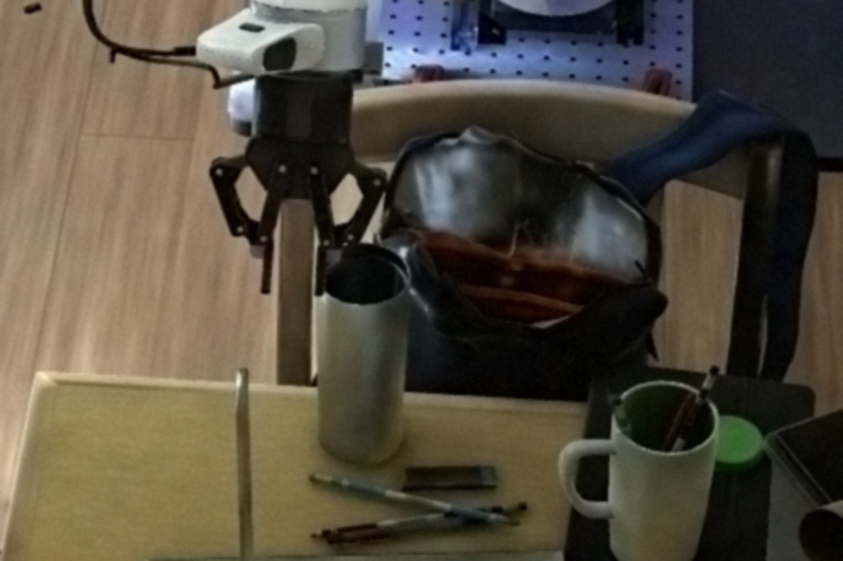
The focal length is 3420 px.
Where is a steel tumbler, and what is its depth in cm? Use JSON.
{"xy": [360, 430], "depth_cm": 290.7}
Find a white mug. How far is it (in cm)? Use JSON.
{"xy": [668, 522], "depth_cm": 276.7}
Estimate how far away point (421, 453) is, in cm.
294.8
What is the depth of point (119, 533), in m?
2.884
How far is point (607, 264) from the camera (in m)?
3.092
